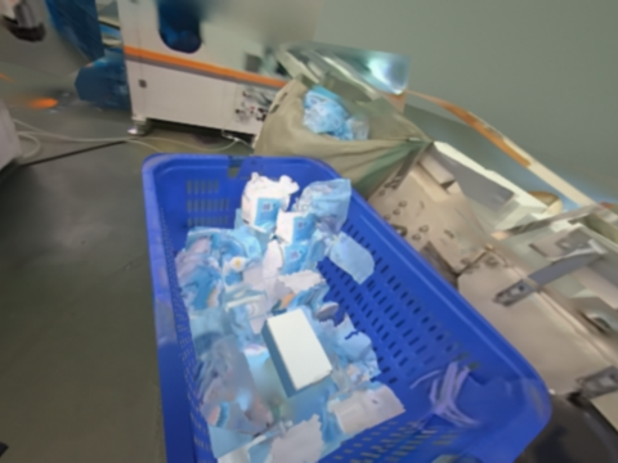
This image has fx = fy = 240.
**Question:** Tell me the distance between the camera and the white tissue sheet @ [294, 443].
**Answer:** about 42.7 cm

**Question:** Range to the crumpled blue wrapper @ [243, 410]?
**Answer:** about 36.4 cm

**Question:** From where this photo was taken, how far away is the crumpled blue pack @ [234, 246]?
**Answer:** about 56.7 cm

